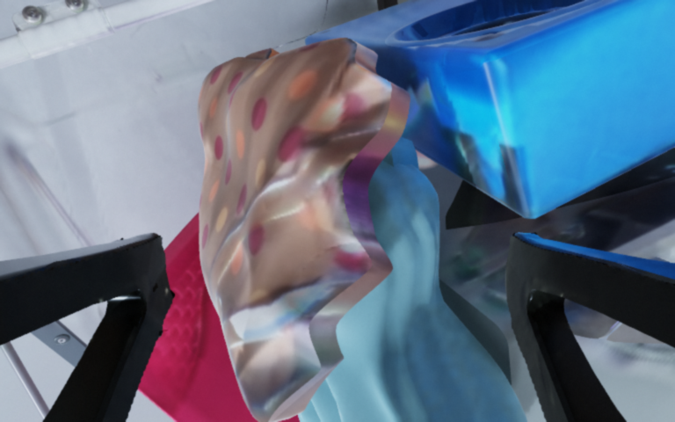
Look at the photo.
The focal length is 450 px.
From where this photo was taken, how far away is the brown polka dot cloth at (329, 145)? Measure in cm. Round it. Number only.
13
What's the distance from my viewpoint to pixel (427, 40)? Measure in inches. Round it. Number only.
7
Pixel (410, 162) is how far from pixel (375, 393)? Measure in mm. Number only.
89
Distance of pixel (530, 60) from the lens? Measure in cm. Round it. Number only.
14
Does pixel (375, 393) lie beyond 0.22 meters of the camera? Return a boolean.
False
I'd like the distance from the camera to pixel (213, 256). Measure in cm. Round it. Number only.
18
